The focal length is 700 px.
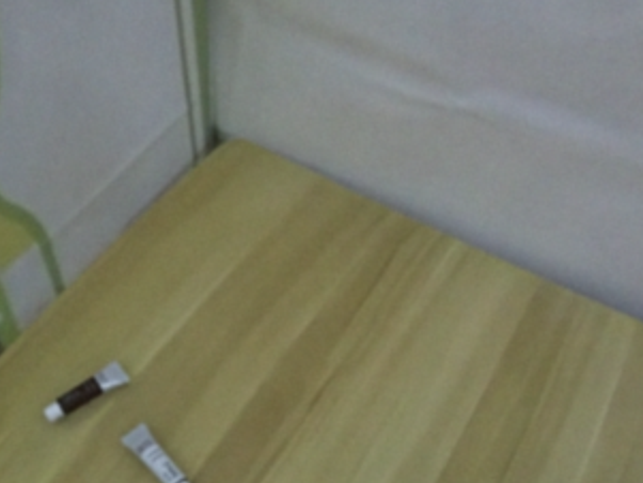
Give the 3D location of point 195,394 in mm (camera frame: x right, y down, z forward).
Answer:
(-89, 105, 477)

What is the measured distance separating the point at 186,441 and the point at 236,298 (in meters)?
0.12

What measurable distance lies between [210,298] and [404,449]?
18.7 centimetres

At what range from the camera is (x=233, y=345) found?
508 millimetres

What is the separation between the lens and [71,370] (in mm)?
481

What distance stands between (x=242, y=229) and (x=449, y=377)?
211 millimetres

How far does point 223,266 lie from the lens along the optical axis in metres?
0.56

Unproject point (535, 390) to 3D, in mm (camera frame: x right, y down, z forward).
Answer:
(158, 111, 498)

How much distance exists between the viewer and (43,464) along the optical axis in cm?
43.0

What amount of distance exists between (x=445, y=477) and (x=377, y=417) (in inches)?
2.50

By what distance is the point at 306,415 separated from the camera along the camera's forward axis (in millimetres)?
473

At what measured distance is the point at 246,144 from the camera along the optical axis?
25.98 inches

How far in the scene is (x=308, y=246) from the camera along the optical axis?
22.76 inches

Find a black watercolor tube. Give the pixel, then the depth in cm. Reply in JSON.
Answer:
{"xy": [75, 394], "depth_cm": 45.5}

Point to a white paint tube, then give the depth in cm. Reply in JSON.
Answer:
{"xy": [142, 439], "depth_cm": 44.1}

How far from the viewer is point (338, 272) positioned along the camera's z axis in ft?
1.84
